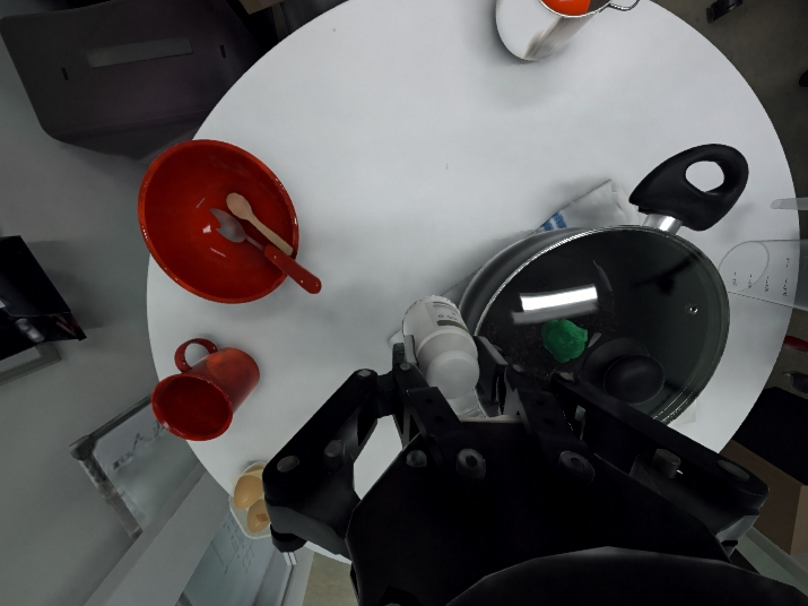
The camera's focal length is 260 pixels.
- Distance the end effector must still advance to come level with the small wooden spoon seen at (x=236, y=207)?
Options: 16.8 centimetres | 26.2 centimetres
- 16.8 centimetres
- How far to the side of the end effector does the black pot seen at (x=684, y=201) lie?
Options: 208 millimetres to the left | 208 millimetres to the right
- 208 millimetres to the right
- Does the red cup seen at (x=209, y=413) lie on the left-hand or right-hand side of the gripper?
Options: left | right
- left
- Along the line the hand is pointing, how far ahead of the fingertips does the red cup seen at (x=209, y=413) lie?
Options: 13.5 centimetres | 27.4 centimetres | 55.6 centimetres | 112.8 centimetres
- 13.5 centimetres
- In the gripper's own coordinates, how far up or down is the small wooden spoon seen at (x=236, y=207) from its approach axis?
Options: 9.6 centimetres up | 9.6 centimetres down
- 9.6 centimetres up
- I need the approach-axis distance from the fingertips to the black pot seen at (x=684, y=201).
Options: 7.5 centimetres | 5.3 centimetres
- 7.5 centimetres
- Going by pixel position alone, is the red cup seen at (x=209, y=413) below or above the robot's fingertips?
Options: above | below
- below
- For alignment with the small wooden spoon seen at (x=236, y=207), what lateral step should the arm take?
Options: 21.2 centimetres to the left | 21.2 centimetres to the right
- 21.2 centimetres to the left
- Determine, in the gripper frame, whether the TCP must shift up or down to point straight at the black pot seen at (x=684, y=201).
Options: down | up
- up
